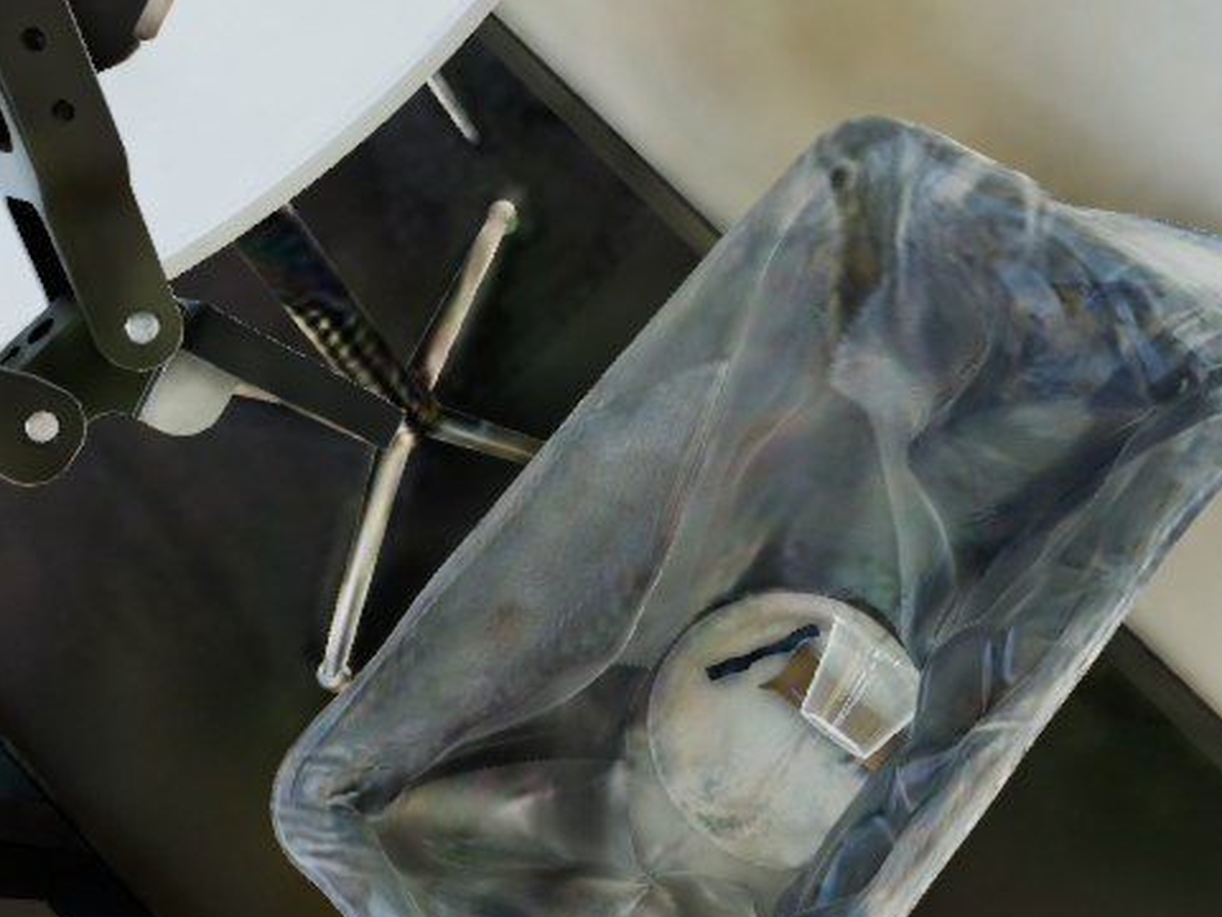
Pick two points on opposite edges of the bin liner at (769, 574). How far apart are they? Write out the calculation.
Physical size ≈ 28.0 cm
Opposite edges: (572, 411), (1010, 775)
Size in pixels = sqrt((1010 - 572)^2 + (775 - 411)^2) = 570 px
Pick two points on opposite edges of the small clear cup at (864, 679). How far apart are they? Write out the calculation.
Physical size ≈ 7.7 cm
Opposite edges: (827, 735), (885, 648)
Size in pixels = sqrt((885 - 827)^2 + (735 - 648)^2) = 105 px
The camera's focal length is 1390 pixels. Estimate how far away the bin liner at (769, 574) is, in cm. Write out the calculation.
Distance from the camera = focal length * physical size / size in pixels = 1390 * 28.0 / 570 = 68.3 cm
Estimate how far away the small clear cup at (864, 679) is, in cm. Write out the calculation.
Distance from the camera = focal length * physical size / size in pixels = 1390 * 7.7 / 105 = 101.9 cm
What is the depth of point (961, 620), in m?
0.948
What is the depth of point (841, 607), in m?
1.065
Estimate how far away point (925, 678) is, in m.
0.674
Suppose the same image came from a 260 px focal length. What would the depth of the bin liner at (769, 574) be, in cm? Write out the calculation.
Distance from the camera = focal length * physical size / size in pixels = 260 * 28.0 / 570 = 12.8 cm
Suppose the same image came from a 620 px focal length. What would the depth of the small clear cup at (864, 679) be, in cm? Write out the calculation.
Distance from the camera = focal length * physical size / size in pixels = 620 * 7.7 / 105 = 45.5 cm
